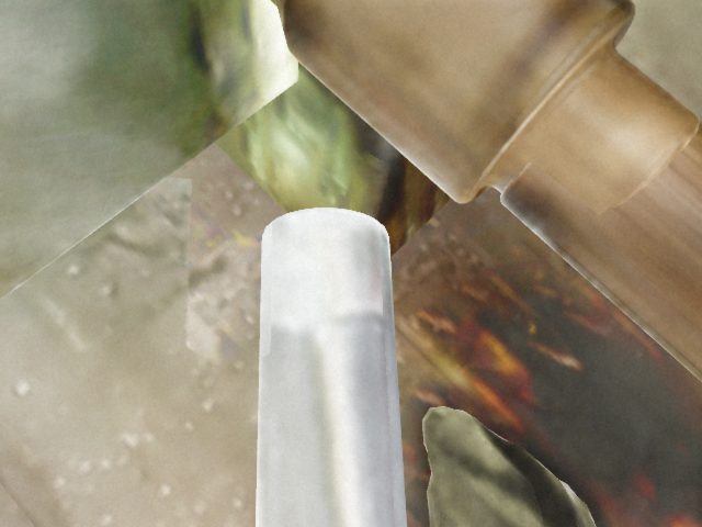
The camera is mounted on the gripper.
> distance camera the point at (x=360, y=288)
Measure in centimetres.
Depth: 9.4 cm.
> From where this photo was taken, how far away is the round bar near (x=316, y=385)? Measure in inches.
It's roughly 3.5 in from the lens.
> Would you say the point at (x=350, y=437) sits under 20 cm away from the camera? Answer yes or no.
Yes
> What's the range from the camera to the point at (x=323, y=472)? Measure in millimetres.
Roughly 83 mm.
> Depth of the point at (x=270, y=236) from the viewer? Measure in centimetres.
Around 10.1 cm.
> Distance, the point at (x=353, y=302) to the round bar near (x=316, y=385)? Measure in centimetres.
Around 1.4 cm, point to point.
